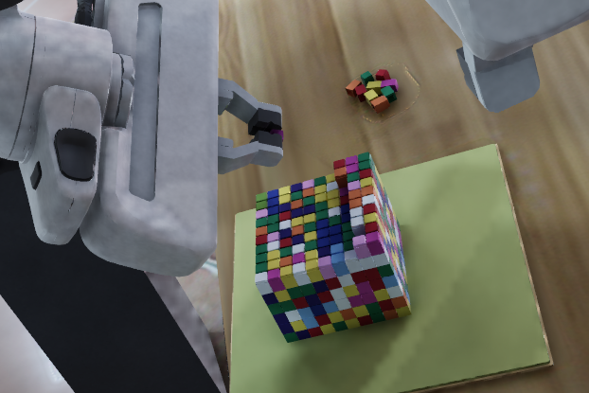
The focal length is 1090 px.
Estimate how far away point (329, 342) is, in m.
0.676
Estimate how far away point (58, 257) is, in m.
1.103
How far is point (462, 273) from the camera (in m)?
0.672
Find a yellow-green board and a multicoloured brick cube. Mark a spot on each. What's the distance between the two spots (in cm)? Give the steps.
Yellow-green board: at (441, 235), depth: about 70.3 cm
Multicoloured brick cube: at (311, 234), depth: about 66.8 cm
Offset across the image: about 8.9 cm
Depth offset = 70.3 - 66.8 = 3.5 cm
Total distance = sqrt(offset across the image^2 + depth offset^2) = sqrt(8.9^2 + 3.5^2) = 9.6 cm
